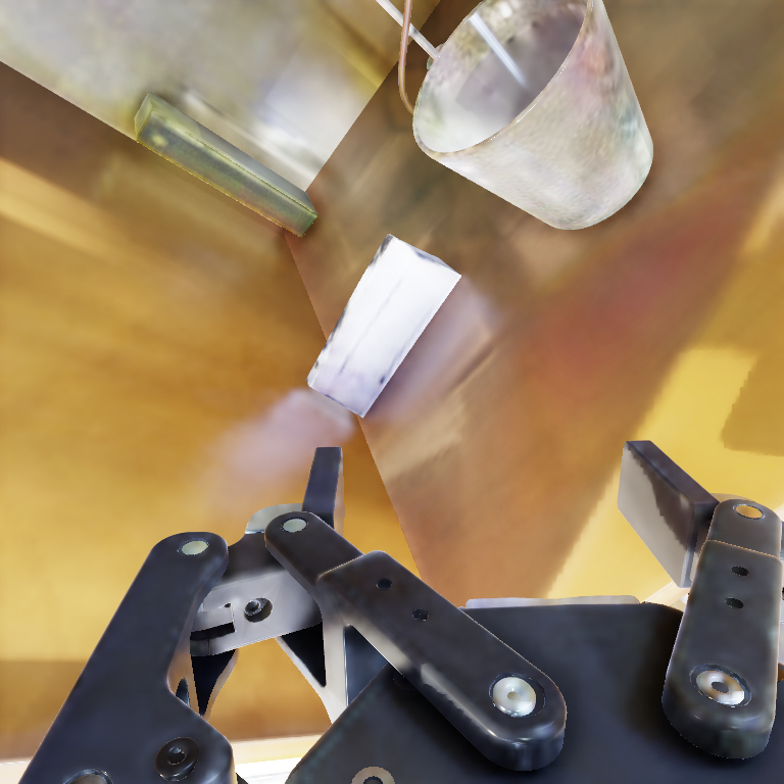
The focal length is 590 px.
* **forward gap from the gripper tips along the tool axis to the cup @ (x=570, y=93):** 4.6 cm
* **the long thin box @ (x=206, y=154) forward distance from tips along the tool axis:** 24.8 cm
* **the long thin box @ (x=206, y=154) side relative to gripper (left/right):** left
* **forward distance from the gripper tips along the tool axis to the white box @ (x=384, y=337):** 13.6 cm
* **fingertip-to-cord @ (x=409, y=106) distance:** 25.7 cm
* **fingertip line-up move for the white box @ (x=384, y=337):** 2.5 cm to the left, 0.4 cm up
